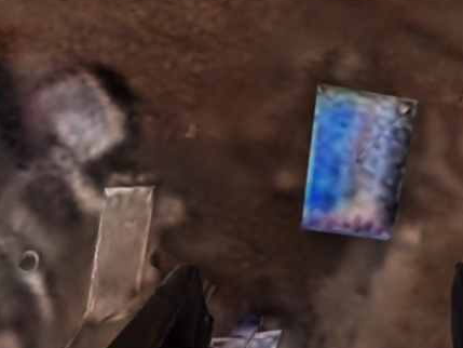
- the blue block at <349, 120> along-axis offset from fingertips (cm): 4.2
- Euclidean distance to the spot at <351, 147> from fingertips (cm): 3.7
- the blue block at <349, 120> side-to-side offset from the gripper axis (cm; positive means right): 0.6
